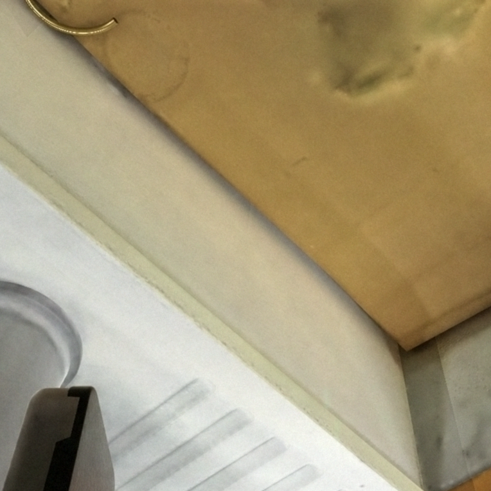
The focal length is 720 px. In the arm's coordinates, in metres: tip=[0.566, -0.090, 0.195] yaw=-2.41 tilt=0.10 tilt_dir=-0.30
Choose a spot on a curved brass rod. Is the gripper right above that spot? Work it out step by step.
Curved brass rod: at (107, 24)
Going straight down, the gripper lands at: (325, 5)
Offset right in the image: about -0.080 m
Offset up in the image: about -0.009 m
Image right, in the arm's axes = (cos(yaw), sin(yaw)) = (cos(-2.41), sin(-2.41)) = (-0.744, -0.668)
Image up, in the arm's axes = (-sin(yaw), cos(yaw)) = (0.668, -0.744)
Move = offset right * image right + offset up * image up = -0.080 * (-0.744, -0.668) + (-0.009) * (0.668, -0.744) = (0.054, 0.060) m
Target = tip + move = (0.566, -0.090) + (0.054, 0.060) = (0.620, -0.030) m
Length of the move = sqrt(0.054^2 + 0.060^2) = 0.081 m
Lined up (within 0.02 m)? 0.081 >= 0.02, so no
